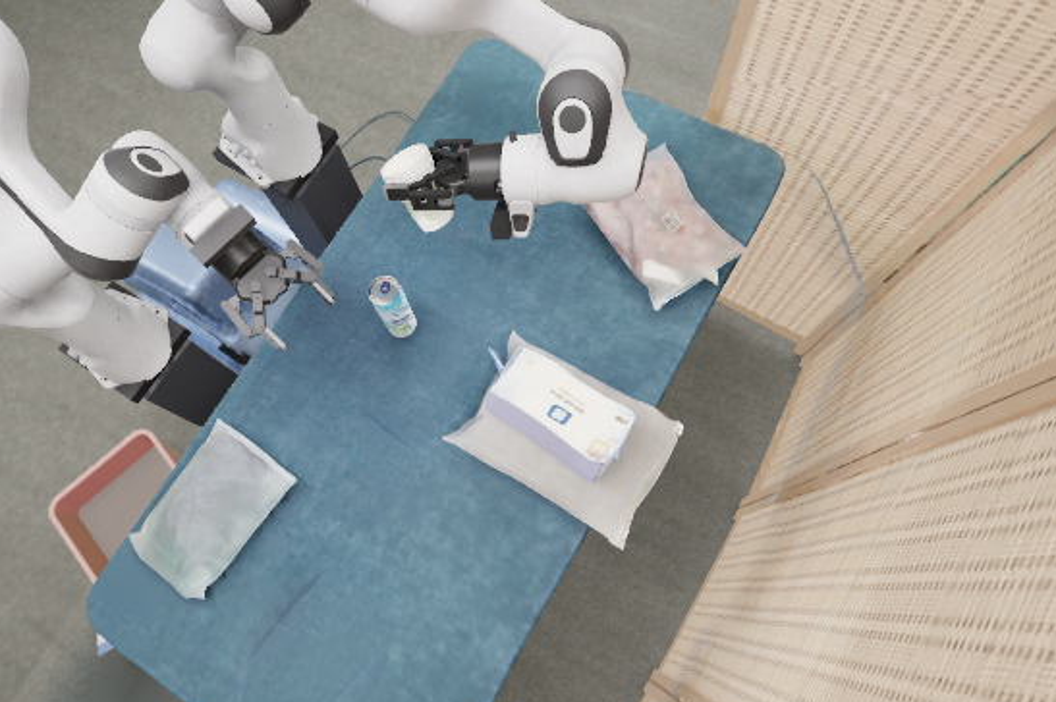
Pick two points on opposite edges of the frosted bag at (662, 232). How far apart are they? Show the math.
Physical size ≈ 16.4 cm
Edges: (625, 262), (698, 206)
Size in pixels = √((698 − 625)² + (262 − 206)²) = 92 px
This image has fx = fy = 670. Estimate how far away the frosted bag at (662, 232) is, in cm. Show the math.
Depth = focal length × physical size ÷ size in pixels = 670 × 16.4 ÷ 92 = 119.4 cm
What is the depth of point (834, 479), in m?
1.166
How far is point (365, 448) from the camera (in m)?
1.202
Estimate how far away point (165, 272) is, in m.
1.322
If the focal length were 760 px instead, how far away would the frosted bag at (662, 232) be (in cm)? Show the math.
Depth = focal length × physical size ÷ size in pixels = 760 × 16.4 ÷ 92 = 135.5 cm
